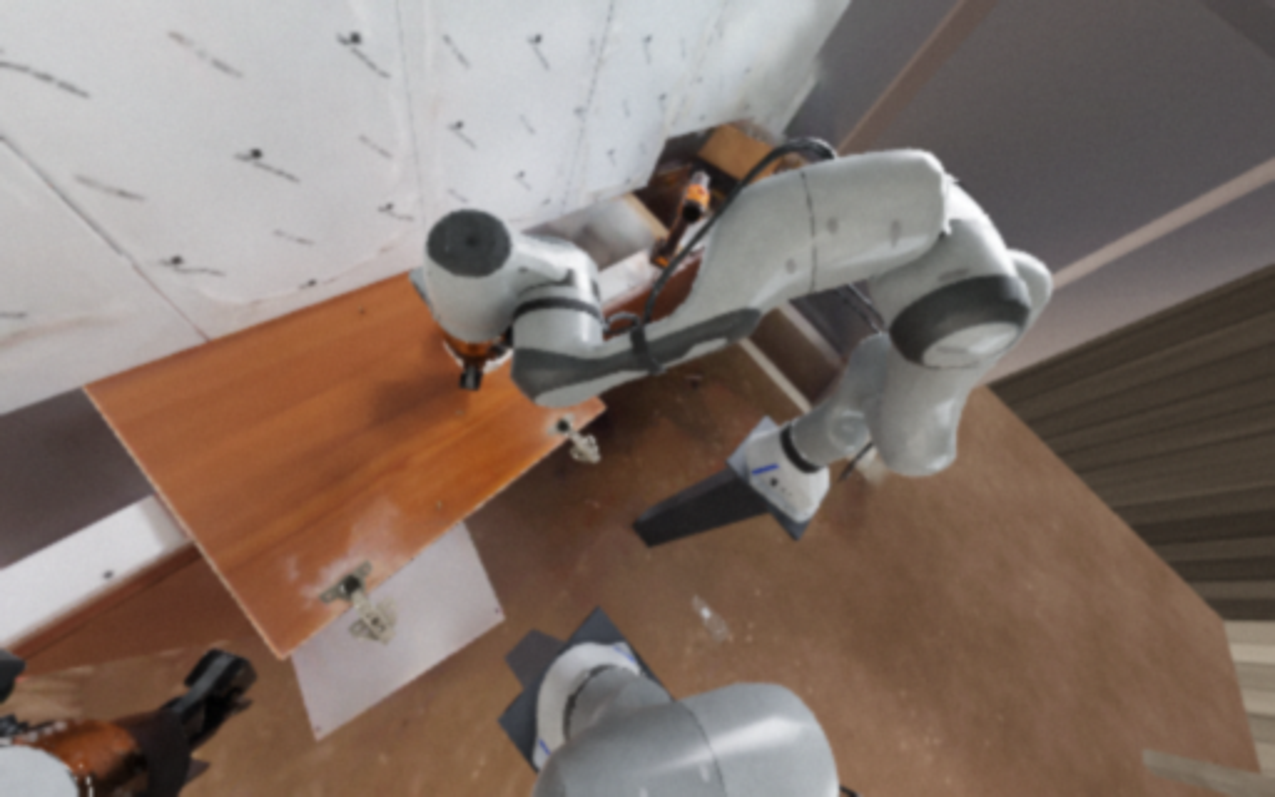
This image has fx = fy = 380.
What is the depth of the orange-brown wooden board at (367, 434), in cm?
66.3
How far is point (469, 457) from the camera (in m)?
0.66
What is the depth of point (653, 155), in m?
1.11
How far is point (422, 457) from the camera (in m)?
0.64
